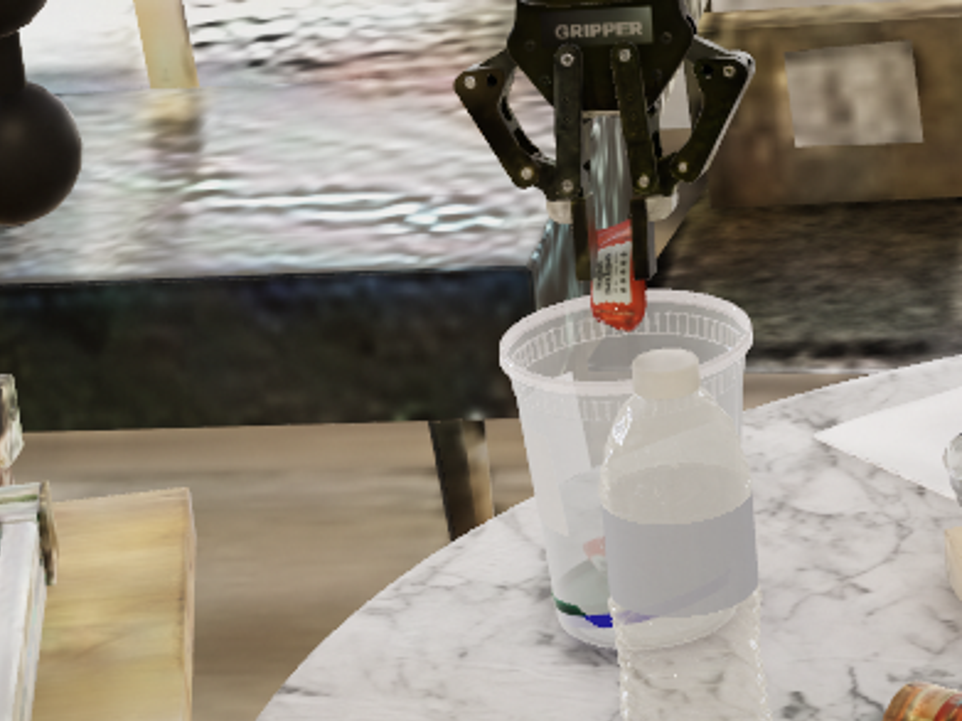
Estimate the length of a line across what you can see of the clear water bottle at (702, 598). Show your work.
True size ≈ 6.5 cm
Opposite edges: (607, 607), (762, 593)
Size in the image = √((762 − 607)² + (607 − 593)²) = 156 px
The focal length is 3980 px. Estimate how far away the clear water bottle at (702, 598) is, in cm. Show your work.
Distance = focal length × true size ÷ size in the image = 3980 × 6.5 ÷ 156 = 165.8 cm
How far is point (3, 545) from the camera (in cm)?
180.7
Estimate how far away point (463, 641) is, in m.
1.86
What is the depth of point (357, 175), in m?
3.52
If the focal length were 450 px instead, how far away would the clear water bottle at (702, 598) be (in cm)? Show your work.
Distance = focal length × true size ÷ size in the image = 450 × 6.5 ÷ 156 = 18.8 cm
